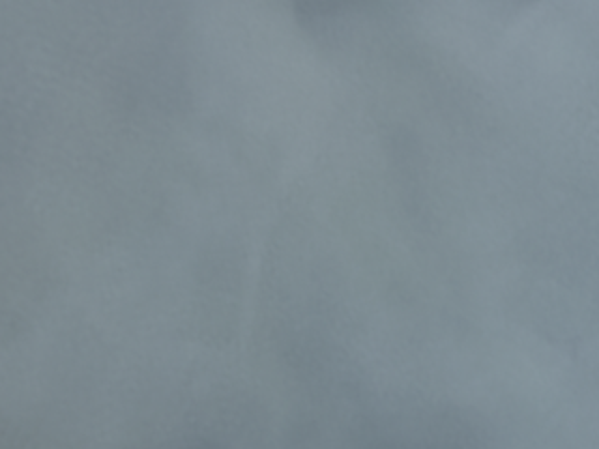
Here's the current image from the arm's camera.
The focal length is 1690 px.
<question>What distance is point (551, 311) from the camera at? A rough figure will do. Don't use digits.</question>
<answer>Thirty-two centimetres</answer>
<question>how far away is point (465, 212) from the camera in this shot
A rough figure will do. Don't use digits.</question>
<answer>Thirty-two centimetres</answer>
<question>From where this photo was taken, how far away is point (43, 333)? A rough figure will do. Don't use digits.</question>
<answer>Twenty-six centimetres</answer>
<question>Let me check the distance from point (452, 15) to point (551, 311). A rough figure will do. Don't use digits.</question>
<answer>Six centimetres</answer>
